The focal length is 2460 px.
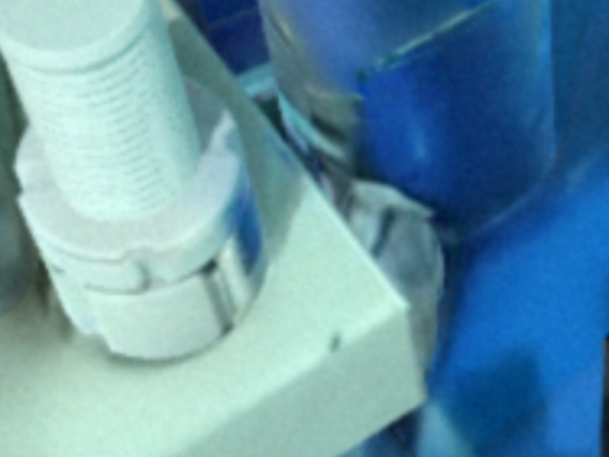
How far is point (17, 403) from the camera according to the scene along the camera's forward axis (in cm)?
59.4

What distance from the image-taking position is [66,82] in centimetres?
50.1

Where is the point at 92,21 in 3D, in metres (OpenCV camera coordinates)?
(-0.043, -0.042, 0.495)

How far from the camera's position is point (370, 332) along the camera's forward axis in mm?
594

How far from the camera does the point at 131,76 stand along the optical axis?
0.509m

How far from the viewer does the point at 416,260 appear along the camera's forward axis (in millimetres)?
843

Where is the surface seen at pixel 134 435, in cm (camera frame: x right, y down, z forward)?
(-4.1, 5.0, 58.6)

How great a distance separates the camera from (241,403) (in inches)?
23.14

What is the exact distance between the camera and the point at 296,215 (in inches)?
24.04

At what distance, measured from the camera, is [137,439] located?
586 millimetres

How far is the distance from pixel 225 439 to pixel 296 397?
0.067 ft

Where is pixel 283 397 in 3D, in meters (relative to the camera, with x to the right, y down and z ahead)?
(-0.005, 0.041, 0.592)

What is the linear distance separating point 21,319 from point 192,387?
0.048m

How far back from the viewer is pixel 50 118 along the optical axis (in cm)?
51.7
